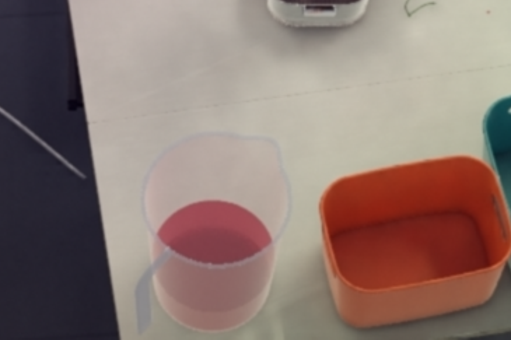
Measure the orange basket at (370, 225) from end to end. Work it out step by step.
Physical size ≈ 25.9 cm
Endpoints: (323, 258), (510, 221)
Size in the image = √((510 - 323)² + (258 - 221)²) = 191 px
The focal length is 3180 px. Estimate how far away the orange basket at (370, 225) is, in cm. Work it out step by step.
Depth = focal length × physical size / size in the image = 3180 × 25.9 / 191 = 431.2 cm
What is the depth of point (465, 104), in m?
4.531
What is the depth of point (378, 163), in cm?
447.7
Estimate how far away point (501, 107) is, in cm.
438.6
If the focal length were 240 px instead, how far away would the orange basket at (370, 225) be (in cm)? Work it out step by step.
Depth = focal length × physical size / size in the image = 240 × 25.9 / 191 = 32.5 cm
